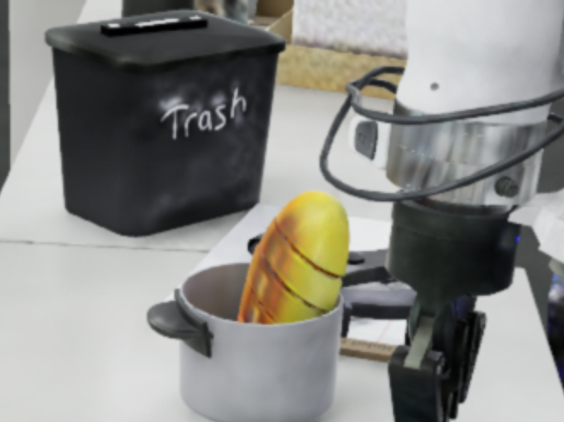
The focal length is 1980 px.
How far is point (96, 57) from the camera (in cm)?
169.9
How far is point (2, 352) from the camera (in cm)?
150.7
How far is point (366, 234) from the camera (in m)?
1.796
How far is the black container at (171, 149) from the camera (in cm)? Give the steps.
Real size: about 18.7 cm
Opposite edges: (59, 140), (266, 147)
Size in pixels = sqrt((266 - 59)^2 + (147 - 140)^2) = 207 px
Distance from the camera = focal length * real size / size in pixels = 1980 * 18.7 / 207 = 178.9 cm
